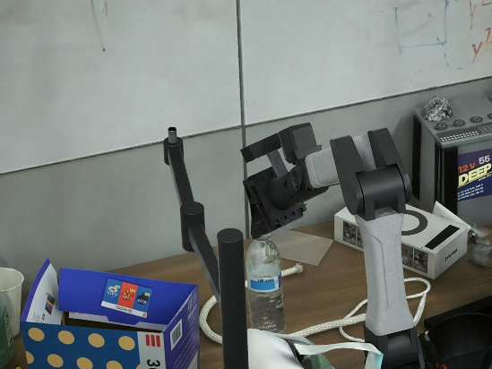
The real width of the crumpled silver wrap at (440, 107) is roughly 0.05 metres.
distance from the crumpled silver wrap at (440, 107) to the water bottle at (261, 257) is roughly 0.54 metres
